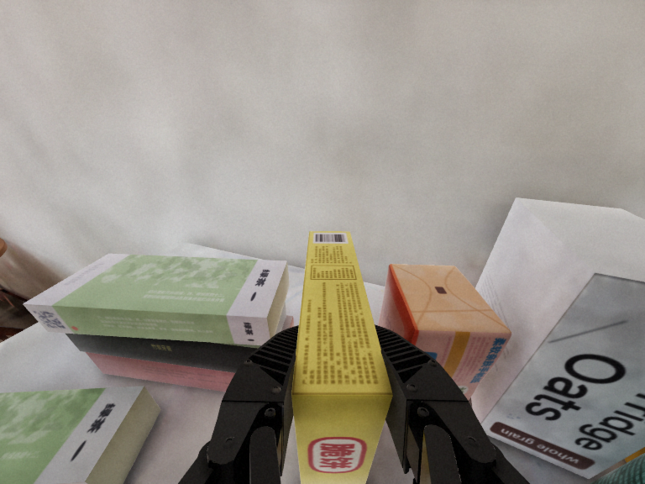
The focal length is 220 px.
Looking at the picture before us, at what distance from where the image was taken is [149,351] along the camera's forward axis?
0.620 ft

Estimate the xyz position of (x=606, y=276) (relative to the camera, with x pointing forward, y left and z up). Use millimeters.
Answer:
(103, -133, -16)

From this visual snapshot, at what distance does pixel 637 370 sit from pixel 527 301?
0.166 ft

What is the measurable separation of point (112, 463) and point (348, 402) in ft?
0.595

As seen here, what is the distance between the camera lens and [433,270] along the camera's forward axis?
19.9cm

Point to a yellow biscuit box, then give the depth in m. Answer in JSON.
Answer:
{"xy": [336, 439], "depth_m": 0.108}

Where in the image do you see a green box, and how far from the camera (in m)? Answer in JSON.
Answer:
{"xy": [244, 284], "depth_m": 0.184}

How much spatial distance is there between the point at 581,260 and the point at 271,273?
199 mm

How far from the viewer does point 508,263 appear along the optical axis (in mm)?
189

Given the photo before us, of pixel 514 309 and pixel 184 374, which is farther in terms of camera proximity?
pixel 184 374

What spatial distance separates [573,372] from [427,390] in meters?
0.119

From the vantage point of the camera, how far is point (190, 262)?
8.32 inches

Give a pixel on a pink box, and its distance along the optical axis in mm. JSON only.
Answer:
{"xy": [204, 381], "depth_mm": 203}

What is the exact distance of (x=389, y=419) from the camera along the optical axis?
0.095 meters

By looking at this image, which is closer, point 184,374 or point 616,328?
point 616,328

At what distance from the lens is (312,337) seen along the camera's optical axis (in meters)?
0.113

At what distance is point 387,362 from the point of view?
0.323ft

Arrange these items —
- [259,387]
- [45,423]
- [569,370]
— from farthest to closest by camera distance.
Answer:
[45,423] → [569,370] → [259,387]

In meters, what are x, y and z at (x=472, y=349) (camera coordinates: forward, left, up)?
(0.147, -0.101, -0.072)

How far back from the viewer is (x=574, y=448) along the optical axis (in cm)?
15.2
